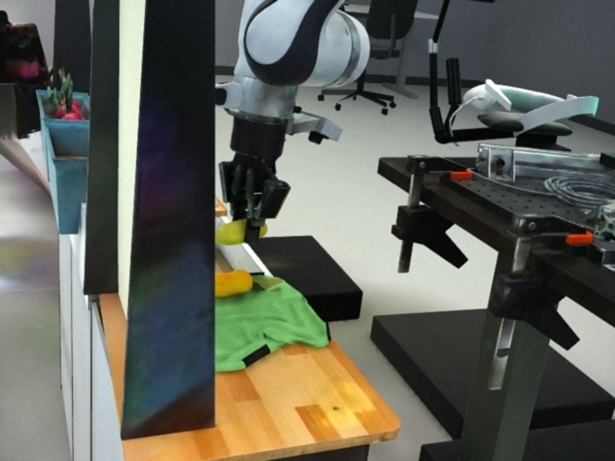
The estimated depth of the orange yellow vegetable near (229, 289) from the camera is 40 inches.
Between the toy radish near (70, 115) and point (35, 342), the one closer to the camera is the toy radish near (70, 115).
The z-distance from the camera to the yellow banana near (228, 230) is 40 inches.
The scene depth at point (174, 202) is 26 inches.
The distance between the lens and point (101, 370) is 37 inches.
The depth of point (460, 198) is 41 inches.
